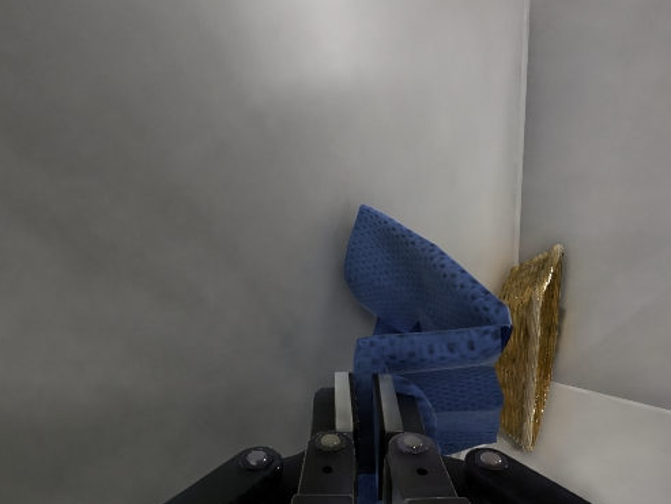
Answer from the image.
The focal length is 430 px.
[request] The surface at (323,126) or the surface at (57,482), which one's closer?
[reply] The surface at (57,482)
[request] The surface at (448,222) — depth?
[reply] Approximately 14.5in
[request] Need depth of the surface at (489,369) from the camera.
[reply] Approximately 6.8in
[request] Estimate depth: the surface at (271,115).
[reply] Approximately 6.9in
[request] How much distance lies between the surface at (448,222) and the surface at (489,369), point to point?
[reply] Approximately 8.3in
